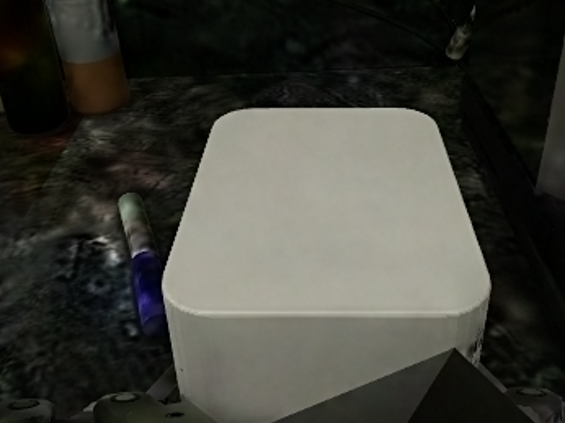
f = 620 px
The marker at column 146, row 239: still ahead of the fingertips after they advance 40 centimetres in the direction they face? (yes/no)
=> No
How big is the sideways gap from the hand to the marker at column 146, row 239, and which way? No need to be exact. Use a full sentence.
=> The TCP must translate sideways to align with the marker at column 146, row 239, by 5 inches left.
